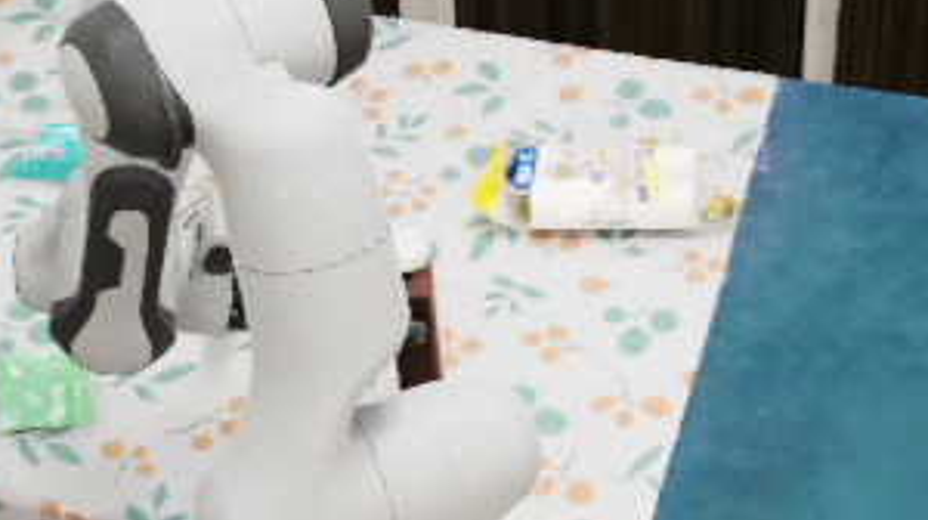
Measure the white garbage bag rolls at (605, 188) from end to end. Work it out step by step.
Physical size ≈ 21.7 cm
Edge pixels: (473, 188), (699, 188)
Size in pixels = 699 − 473 = 226 px
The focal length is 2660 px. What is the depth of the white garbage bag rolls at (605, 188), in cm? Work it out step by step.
Depth = focal length × physical size / size in pixels = 2660 × 21.7 / 226 = 255.4 cm
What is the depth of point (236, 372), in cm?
244.4
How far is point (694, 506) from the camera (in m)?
2.36
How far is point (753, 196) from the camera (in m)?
2.61
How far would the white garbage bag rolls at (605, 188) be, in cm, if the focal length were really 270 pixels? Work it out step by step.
Depth = focal length × physical size / size in pixels = 270 × 21.7 / 226 = 25.9 cm
